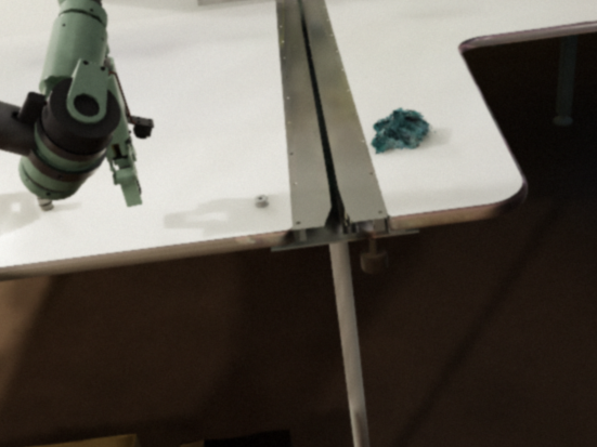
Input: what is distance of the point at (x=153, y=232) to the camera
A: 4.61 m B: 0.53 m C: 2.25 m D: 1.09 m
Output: D
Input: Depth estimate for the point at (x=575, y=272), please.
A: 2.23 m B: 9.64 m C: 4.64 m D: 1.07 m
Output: A
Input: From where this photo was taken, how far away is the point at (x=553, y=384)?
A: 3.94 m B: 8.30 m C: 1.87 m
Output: C
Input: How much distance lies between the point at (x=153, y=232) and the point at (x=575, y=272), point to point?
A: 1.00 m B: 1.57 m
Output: B
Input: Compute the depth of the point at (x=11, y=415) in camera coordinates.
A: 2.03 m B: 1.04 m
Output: A
